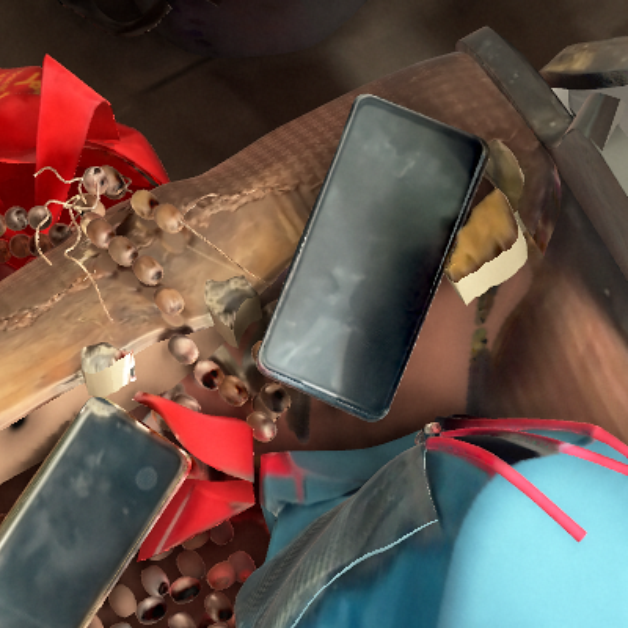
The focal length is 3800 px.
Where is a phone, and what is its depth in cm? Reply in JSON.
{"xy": [49, 534], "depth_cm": 186.9}
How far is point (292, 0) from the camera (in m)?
2.254
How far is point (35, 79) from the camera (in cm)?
213.3
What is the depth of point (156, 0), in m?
2.242
